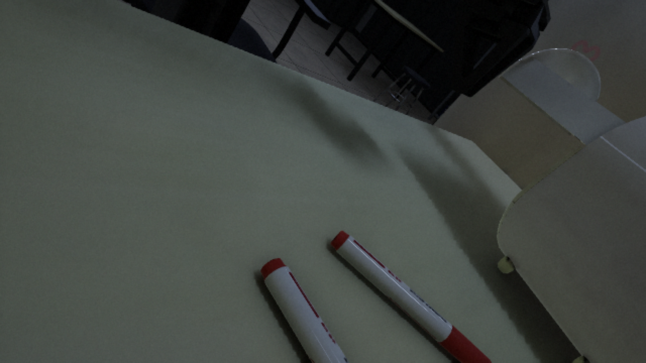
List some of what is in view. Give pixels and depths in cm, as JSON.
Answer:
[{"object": "red capped marker", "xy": [412, 299], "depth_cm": 27.4}]

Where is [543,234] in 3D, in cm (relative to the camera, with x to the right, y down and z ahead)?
(21.4, 5.1, 38.2)

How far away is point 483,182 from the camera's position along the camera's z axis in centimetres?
74.8

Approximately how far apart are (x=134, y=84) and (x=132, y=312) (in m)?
0.187

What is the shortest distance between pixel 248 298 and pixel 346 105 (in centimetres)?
41.5

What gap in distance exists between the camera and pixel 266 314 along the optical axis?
20.8 centimetres

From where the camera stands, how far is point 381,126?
604 mm

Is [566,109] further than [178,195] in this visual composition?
Yes

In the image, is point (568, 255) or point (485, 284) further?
point (485, 284)

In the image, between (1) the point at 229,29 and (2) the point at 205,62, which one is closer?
(2) the point at 205,62

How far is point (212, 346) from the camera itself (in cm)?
17.6

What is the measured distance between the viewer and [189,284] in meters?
0.192

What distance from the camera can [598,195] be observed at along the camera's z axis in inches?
13.95

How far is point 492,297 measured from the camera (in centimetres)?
38.9

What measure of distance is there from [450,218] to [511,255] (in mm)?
81

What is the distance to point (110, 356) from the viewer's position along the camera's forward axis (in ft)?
0.488

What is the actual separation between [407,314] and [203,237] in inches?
5.98

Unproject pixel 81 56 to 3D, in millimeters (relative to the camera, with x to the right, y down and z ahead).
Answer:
(-169, -87, 276)
